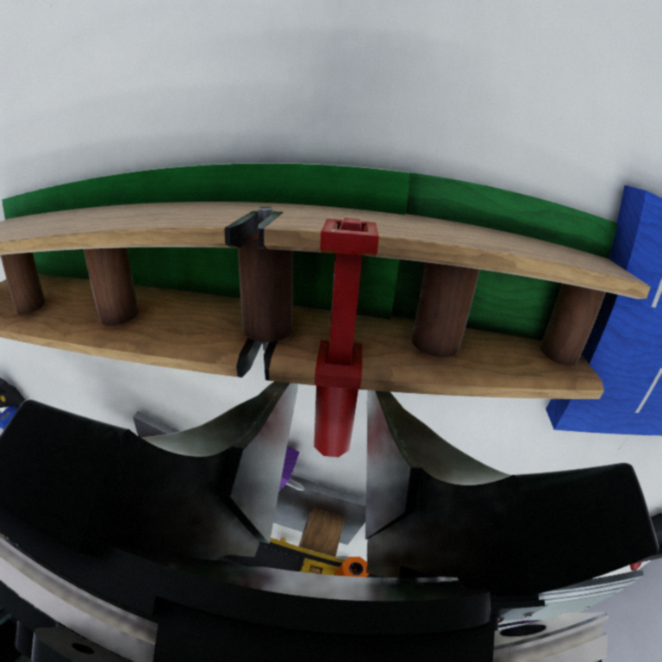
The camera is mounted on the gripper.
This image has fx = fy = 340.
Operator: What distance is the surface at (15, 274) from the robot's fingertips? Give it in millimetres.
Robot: ~175 mm
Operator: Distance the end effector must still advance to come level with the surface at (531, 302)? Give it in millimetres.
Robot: ~26 mm
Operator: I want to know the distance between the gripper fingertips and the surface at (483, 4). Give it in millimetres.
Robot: ~166 mm
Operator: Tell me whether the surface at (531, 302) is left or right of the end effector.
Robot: right
